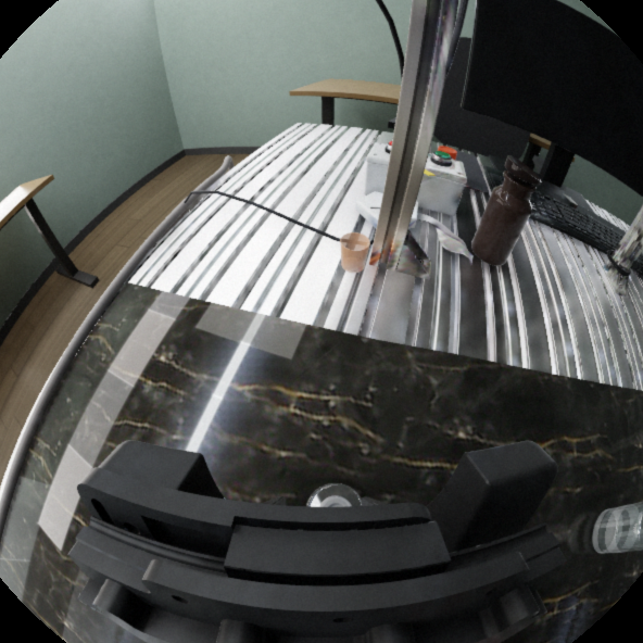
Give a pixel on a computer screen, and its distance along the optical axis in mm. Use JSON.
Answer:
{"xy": [545, 101], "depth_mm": 318}

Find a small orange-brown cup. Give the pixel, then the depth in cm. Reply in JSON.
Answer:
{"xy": [352, 260], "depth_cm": 26.7}

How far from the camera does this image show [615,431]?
0.163 m

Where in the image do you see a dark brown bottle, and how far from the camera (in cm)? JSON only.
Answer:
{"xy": [497, 239], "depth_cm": 26.3}

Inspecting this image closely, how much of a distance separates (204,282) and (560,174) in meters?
0.770

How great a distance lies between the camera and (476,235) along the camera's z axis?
0.962 ft

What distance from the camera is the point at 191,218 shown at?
0.354m

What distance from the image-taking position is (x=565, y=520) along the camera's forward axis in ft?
0.424

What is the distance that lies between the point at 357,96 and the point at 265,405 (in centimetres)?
144.2

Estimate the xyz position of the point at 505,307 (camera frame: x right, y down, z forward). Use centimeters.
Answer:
(19.7, -1.4, 25.9)

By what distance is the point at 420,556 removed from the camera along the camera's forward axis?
0.026 meters

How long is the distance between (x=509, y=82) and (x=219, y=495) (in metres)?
0.702

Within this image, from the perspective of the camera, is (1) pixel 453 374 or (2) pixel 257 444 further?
(1) pixel 453 374

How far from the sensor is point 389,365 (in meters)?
0.223

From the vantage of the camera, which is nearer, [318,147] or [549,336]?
[549,336]

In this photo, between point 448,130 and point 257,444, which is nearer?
point 257,444

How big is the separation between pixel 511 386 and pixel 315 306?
19.3cm

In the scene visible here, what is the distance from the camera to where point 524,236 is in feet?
1.149

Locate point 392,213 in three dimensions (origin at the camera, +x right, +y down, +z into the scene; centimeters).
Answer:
(6.5, -9.9, 24.1)

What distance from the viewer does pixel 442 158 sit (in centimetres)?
30.9
